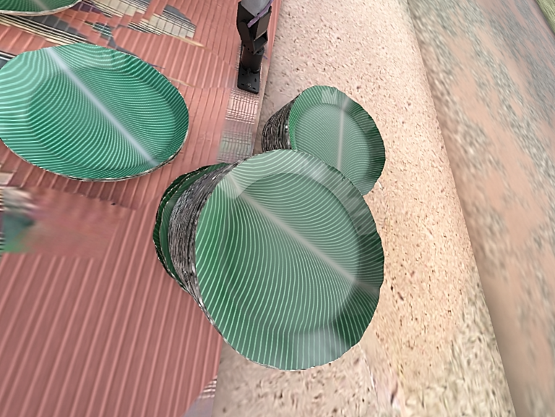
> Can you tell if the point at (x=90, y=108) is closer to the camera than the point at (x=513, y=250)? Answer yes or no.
yes
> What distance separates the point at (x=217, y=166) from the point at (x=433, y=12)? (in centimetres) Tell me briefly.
Approximately 224.2 cm.
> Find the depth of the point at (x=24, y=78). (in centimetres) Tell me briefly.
Maybe 35.4 cm.
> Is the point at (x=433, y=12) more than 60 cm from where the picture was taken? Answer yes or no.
yes
